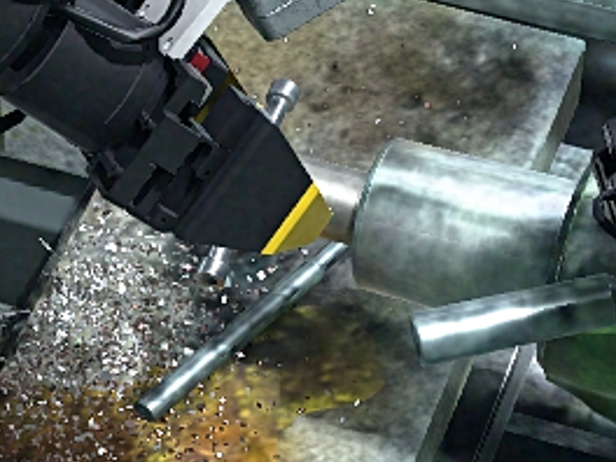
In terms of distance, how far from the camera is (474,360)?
1.608 m

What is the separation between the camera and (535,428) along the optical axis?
165.7 cm

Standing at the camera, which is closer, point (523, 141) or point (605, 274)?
point (605, 274)

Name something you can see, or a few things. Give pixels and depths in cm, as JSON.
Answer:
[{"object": "stepped metal cylinder", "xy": [593, 299], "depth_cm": 130.9}]

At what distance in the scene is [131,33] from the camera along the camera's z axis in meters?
1.209

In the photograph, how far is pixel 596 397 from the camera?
4.632ft

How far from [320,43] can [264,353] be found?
0.219 meters

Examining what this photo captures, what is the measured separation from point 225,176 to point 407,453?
1.049 ft

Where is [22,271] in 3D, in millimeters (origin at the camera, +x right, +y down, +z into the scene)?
(-165, 24, 1799)

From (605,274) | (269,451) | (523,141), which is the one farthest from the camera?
(523,141)

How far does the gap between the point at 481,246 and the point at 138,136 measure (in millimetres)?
222

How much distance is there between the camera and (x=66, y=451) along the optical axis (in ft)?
4.945

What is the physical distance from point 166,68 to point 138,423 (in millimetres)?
330

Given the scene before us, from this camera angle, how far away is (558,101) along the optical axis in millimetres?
1665

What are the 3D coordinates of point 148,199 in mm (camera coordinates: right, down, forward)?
(-63, -12, 1226)

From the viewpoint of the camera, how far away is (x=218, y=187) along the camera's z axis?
122.9cm

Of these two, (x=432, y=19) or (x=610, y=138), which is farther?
(x=432, y=19)

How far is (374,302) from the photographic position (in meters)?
1.572
